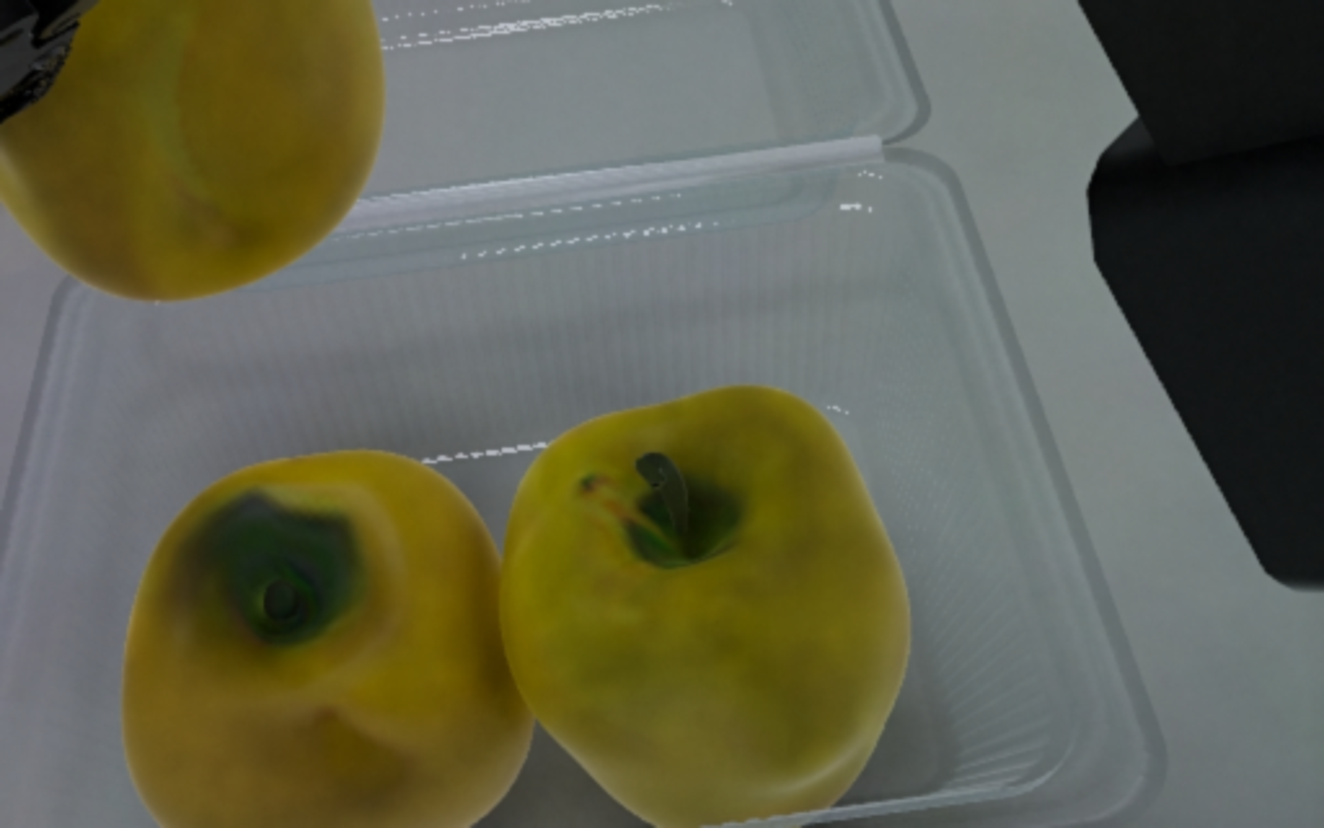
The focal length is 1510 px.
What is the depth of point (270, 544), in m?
0.278
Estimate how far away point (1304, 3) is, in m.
0.101
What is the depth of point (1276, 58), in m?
0.105
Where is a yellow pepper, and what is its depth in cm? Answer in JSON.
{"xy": [658, 565], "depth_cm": 26.7}
